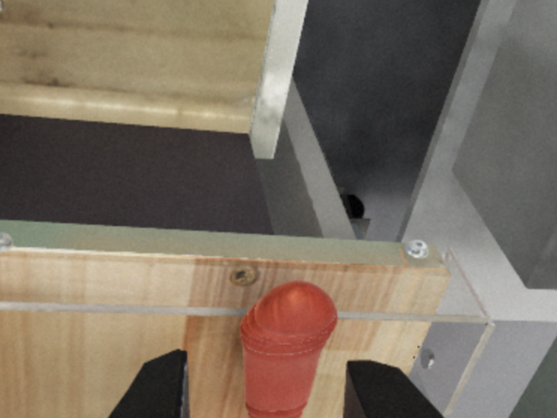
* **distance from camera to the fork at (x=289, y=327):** 14.7 cm
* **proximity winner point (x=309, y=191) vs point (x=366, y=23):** point (x=309, y=191)
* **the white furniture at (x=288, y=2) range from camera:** 23.4 cm
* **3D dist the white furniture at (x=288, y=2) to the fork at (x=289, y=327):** 12.7 cm
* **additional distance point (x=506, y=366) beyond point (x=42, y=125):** 83.2 cm
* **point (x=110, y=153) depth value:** 23.2 cm
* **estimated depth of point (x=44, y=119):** 24.2 cm
